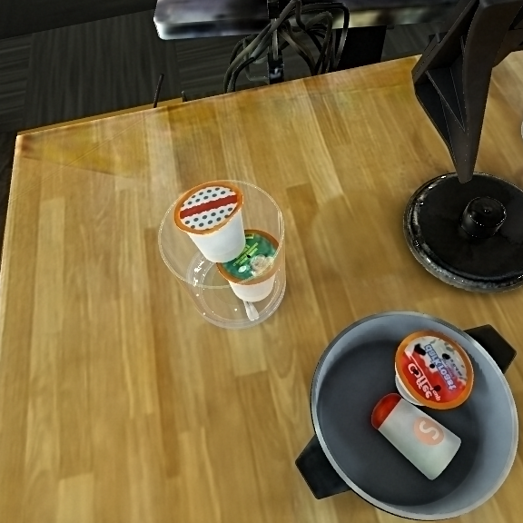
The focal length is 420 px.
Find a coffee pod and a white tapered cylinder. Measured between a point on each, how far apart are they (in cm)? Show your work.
Coffee pod: pixel (446, 383), depth ≈ 28.2 cm
White tapered cylinder: pixel (404, 422), depth ≈ 28.6 cm
Gap in the image plane ≈ 3.8 cm
Depth gap = 28.6 - 28.2 = 0.4 cm
Straight-line distance = √(gap in the image plane² + depth gap²) = √(3.8² + 0.4²) = 3.8 cm
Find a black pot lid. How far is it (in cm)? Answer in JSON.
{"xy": [476, 225], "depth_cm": 35.4}
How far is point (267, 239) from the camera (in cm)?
33.1
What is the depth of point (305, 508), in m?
0.297
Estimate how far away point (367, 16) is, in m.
0.541
